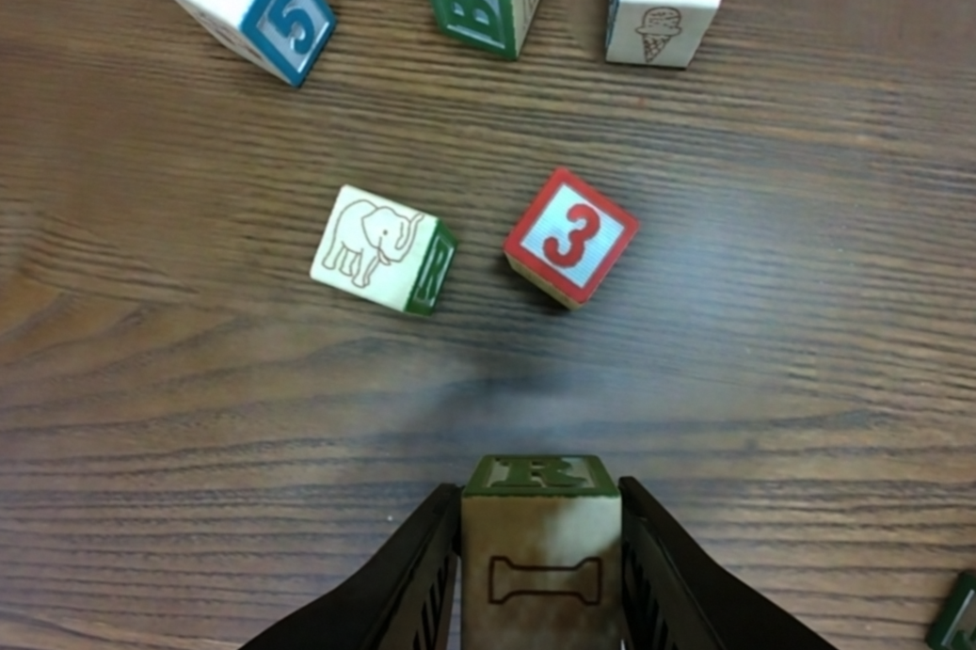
(1) From the tips of the fingers, how far forward along the approach axis is the red topped block at pixel (552,240)?
Solution: About 4.9 cm, forward only.
(2) What lateral offset separates the red topped block at pixel (552,240) from the gripper's fingertips?
Solution: Estimate: 0.5 cm to the right.
(3) wrist cam says up or down from the gripper axis for the red topped block at pixel (552,240)?
Solution: Up, as the camera sees it.
